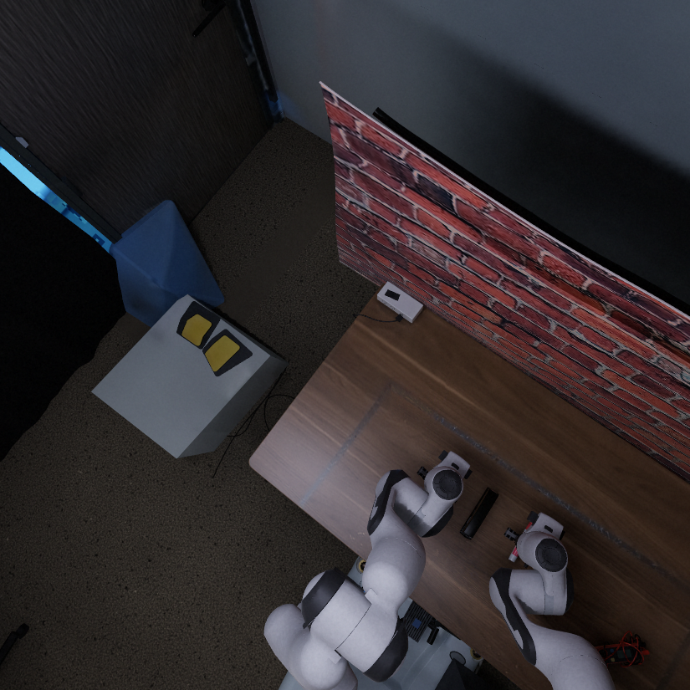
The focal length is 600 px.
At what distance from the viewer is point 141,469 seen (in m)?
2.746

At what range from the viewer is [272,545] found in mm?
2629

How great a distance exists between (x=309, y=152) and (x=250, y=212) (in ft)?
1.435

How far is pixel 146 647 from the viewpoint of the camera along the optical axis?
2.569 m

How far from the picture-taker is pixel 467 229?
1257 mm

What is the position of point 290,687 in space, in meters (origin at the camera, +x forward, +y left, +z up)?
(2.154, 0.192, -1.195)

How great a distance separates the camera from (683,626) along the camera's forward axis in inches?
65.92

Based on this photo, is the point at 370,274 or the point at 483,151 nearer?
the point at 370,274

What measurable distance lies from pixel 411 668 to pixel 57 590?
1.574 metres

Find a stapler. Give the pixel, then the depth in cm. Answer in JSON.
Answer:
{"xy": [476, 514], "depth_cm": 173.0}

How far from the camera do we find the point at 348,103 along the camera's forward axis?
1.131 metres

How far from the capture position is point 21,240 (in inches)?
80.96

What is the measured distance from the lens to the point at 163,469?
2.739 meters

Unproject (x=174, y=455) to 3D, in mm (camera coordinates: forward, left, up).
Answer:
(2485, 707, -455)

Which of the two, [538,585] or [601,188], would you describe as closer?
[538,585]

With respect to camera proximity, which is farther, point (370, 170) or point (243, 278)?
point (243, 278)

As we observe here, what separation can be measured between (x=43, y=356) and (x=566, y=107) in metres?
2.260

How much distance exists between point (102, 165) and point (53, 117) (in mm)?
328
